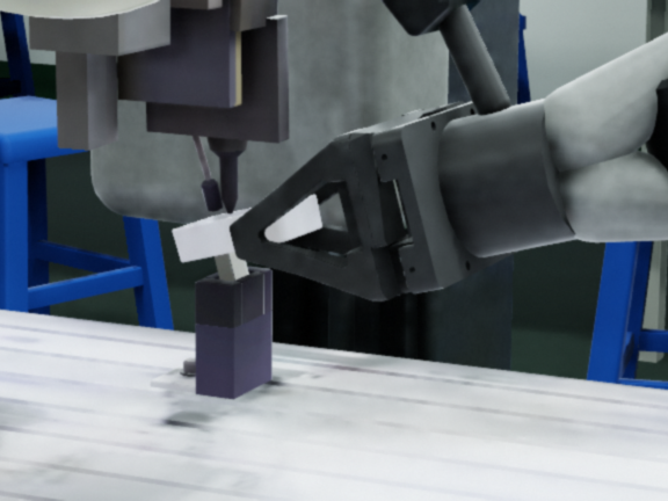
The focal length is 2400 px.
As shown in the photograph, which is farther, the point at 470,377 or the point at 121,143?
the point at 121,143

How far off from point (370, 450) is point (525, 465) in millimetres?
63

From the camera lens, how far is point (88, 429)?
3.171ft

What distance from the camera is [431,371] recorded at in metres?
1.058

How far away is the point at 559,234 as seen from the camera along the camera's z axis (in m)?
0.937

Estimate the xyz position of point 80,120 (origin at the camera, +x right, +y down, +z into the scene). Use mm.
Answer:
(-99, -51, 938)

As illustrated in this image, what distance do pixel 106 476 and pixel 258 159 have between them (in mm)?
269

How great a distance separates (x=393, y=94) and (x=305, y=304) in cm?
20.5

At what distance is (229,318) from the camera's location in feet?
3.297

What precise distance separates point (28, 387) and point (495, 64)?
0.376 m

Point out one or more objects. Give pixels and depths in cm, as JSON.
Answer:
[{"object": "small dark fixture", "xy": [234, 312], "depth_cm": 100.5}]

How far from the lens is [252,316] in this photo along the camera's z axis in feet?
3.346

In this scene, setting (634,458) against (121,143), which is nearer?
(634,458)

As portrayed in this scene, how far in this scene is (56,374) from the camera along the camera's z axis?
1049mm

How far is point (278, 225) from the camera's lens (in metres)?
0.987

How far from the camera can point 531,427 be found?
97.5 centimetres

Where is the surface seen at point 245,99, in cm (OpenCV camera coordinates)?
(-3.5, -6.1, 95.9)

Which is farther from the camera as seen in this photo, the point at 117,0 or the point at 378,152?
the point at 378,152
